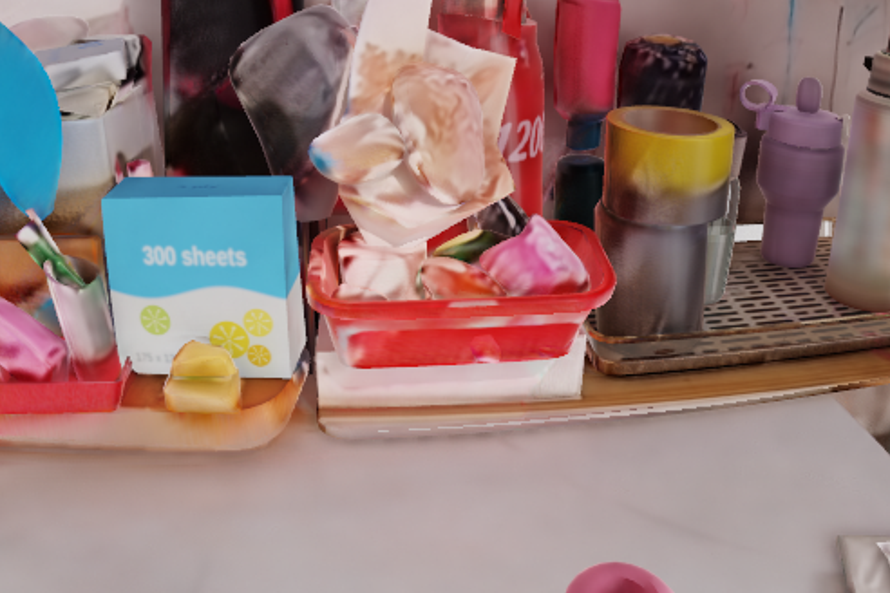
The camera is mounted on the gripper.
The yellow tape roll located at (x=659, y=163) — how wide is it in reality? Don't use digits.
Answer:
One hundred millimetres
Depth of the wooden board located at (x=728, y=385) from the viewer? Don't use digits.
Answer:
Six hundred fifty-eight millimetres
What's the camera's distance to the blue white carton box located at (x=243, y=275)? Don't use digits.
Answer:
Five hundred fifty millimetres
